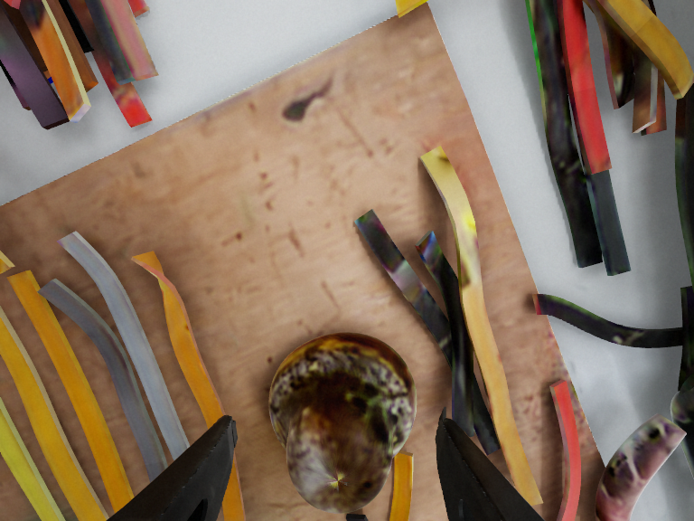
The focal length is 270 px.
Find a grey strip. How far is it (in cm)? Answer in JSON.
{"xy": [53, 287], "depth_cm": 11.0}
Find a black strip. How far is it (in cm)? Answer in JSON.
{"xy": [583, 321], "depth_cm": 12.2}
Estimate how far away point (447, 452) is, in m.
0.08
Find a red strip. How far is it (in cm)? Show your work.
Position in the image: (571, 36)
Opposite edges: (568, 88), (594, 83)
Size in pixels = sqrt((594 - 568)^2 + (88 - 83)^2) = 26 px
Physical size: about 1.0 cm
Distance from the camera = focal length * physical size / size in pixels = 270 * 1.0 / 26 = 10.4 cm
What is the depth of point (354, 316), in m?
0.12
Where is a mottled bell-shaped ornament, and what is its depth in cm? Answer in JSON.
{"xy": [344, 416], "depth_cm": 8.4}
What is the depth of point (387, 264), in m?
0.11
